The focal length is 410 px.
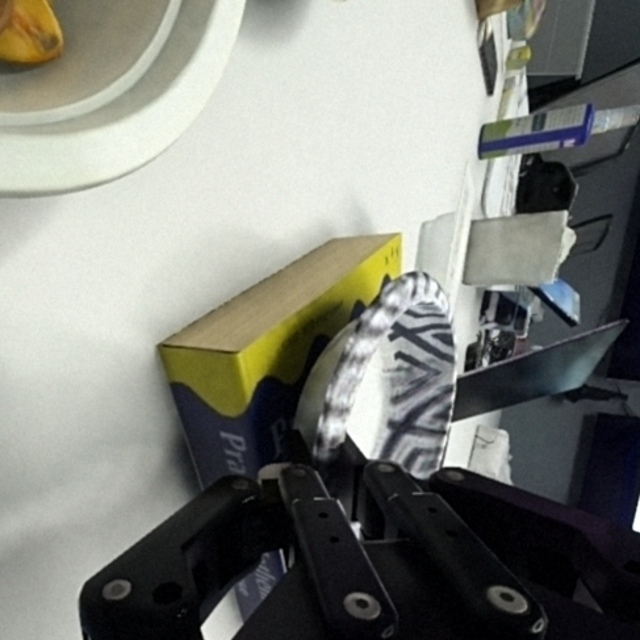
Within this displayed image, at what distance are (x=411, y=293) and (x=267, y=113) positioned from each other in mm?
121

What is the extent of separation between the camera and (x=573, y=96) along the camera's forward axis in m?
1.414

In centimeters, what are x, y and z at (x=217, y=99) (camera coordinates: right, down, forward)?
(-4.9, -8.9, 19.7)

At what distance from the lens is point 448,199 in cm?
64.9

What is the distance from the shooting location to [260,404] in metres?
0.160

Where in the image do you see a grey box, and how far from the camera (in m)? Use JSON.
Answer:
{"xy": [521, 245], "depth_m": 0.799}

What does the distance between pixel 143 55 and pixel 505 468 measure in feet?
5.875

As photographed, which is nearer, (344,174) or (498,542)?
(498,542)

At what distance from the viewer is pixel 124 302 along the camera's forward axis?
147mm

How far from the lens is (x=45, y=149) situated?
0.213 feet

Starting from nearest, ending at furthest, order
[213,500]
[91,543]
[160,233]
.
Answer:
[213,500] → [91,543] → [160,233]

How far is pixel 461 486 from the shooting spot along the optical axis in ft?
0.380

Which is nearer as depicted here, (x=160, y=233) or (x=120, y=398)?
(x=120, y=398)

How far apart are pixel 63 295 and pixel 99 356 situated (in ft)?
0.081

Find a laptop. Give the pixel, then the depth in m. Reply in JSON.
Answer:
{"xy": [481, 393], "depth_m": 0.689}

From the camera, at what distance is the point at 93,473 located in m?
0.132

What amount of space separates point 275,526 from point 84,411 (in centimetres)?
8.0

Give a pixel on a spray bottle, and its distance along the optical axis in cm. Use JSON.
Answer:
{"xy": [581, 122], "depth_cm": 73.8}

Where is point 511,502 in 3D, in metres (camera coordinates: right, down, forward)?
(0.047, 0.050, 0.109)

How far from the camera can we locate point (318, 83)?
0.925 ft
